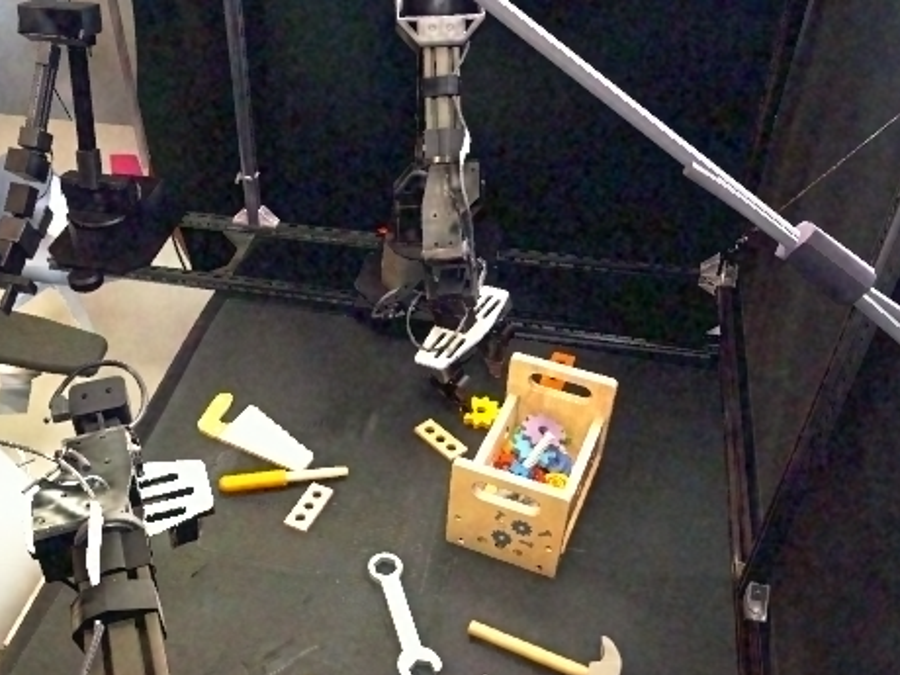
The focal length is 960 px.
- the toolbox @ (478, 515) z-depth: 104.9 cm
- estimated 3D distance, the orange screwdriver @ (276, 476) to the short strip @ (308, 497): 4.7 cm
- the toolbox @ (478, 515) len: 24.0 cm
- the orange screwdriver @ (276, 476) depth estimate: 116.1 cm
